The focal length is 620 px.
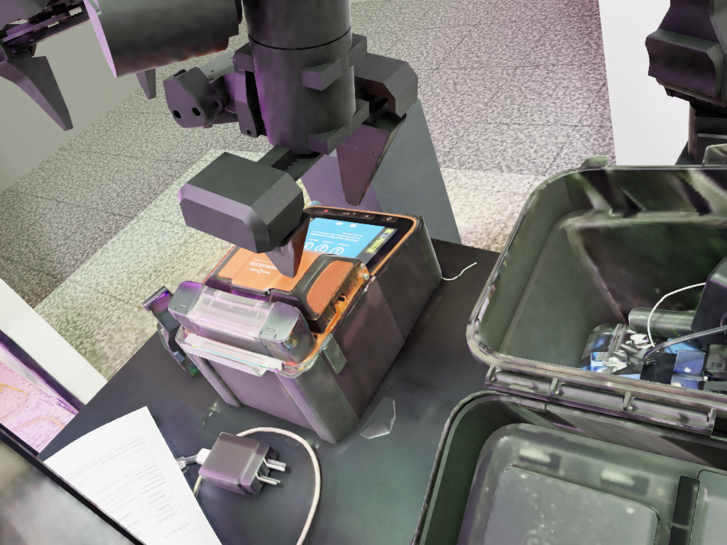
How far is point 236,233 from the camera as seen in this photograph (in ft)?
1.09

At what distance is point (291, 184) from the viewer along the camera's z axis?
339 millimetres

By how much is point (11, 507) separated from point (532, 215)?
35.6 cm

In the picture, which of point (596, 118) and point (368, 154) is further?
point (596, 118)

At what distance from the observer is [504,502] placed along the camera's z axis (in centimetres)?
32.8

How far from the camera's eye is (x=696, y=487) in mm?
291

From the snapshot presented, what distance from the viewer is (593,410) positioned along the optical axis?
0.31 metres

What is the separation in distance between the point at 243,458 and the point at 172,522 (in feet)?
0.23

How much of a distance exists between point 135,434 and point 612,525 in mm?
405

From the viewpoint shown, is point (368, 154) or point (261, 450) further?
point (261, 450)

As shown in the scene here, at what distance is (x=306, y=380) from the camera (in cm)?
44.7

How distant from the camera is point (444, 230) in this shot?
98.2 cm

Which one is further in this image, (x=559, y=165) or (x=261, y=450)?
(x=559, y=165)

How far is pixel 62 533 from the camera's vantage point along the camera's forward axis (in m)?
0.15

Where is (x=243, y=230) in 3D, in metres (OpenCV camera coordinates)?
(-0.063, -0.022, 0.326)

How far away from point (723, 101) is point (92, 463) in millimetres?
591

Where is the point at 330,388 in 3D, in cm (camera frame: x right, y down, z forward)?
(-2.5, 8.7, 46.8)
